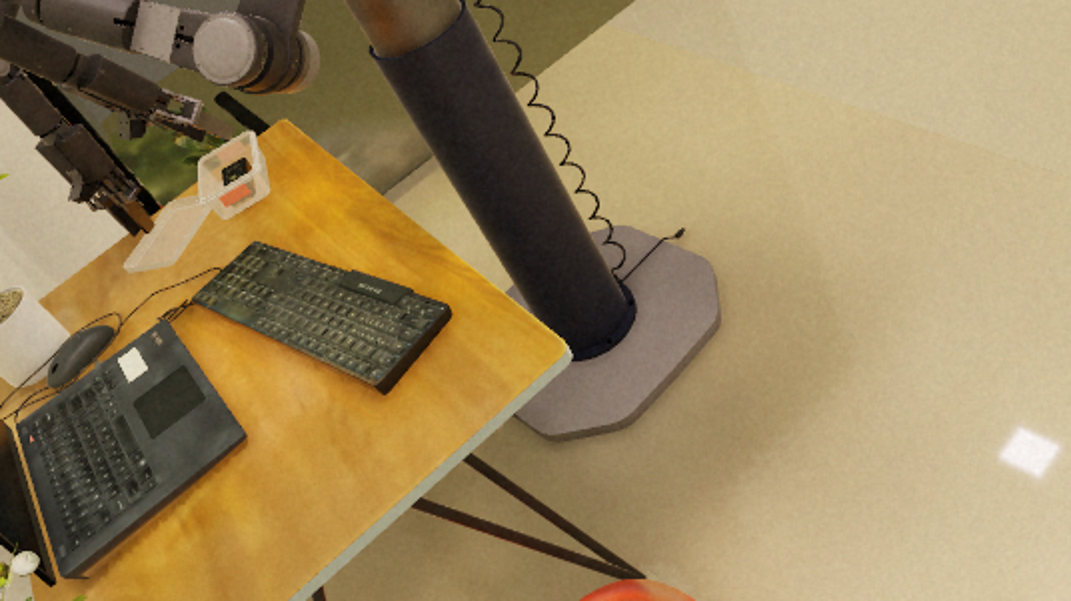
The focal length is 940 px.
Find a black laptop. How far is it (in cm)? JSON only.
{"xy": [106, 470], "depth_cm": 109.0}
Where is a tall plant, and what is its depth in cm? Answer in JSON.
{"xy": [26, 330], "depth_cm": 133.0}
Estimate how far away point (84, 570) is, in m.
0.991
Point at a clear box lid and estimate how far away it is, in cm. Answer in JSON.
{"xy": [146, 254], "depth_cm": 150.7}
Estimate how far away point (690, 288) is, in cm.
188.3
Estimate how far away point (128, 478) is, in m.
1.064
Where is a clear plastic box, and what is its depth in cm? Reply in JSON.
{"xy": [226, 154], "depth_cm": 157.6}
